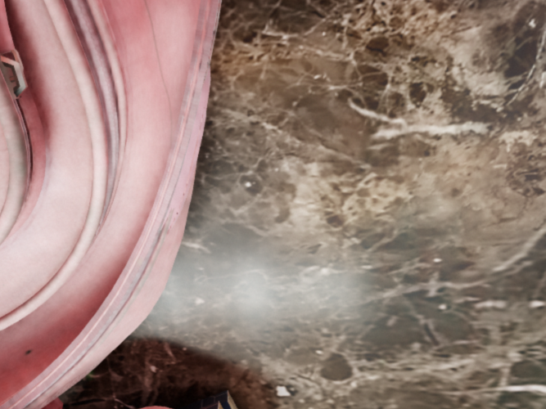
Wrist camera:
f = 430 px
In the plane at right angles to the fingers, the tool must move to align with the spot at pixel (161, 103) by 20 millimeters to the left and 52 millimeters up.
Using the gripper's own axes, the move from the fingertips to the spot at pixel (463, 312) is 117 millimeters to the right, 55 millimeters down and 100 millimeters forward.
